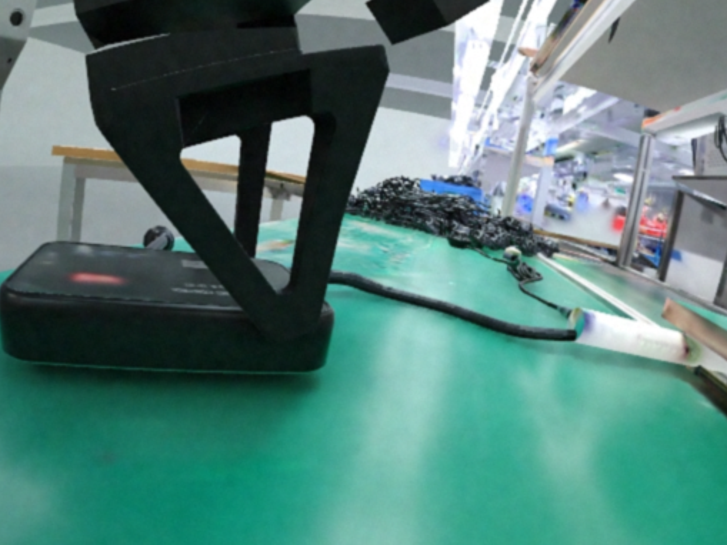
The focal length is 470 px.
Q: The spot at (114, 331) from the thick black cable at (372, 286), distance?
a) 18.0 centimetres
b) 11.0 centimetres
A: a
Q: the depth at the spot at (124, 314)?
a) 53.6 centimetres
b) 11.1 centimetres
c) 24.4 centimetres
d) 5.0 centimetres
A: b
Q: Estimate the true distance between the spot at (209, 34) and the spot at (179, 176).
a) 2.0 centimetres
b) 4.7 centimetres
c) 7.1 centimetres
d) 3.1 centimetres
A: d
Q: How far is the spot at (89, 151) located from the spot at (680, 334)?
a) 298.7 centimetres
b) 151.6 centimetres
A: b
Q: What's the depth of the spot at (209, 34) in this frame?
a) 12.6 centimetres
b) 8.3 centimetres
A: b
